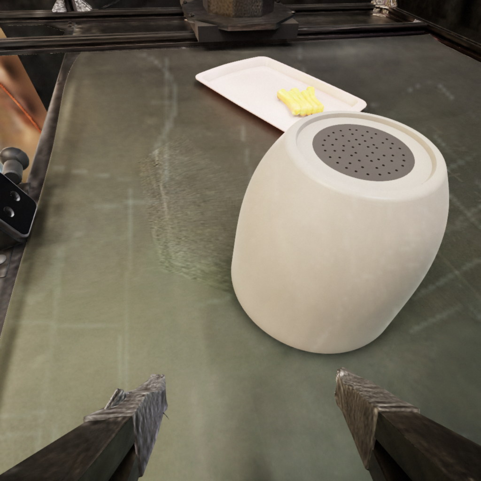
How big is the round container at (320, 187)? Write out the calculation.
Actual size ≈ 14.2 cm
Edges: (291, 346), (383, 116)
Apparent size = √((383 − 291)² + (346 − 116)²) = 248 px
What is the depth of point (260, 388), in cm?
17.0
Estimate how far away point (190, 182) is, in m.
0.287
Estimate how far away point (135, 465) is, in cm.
8.7
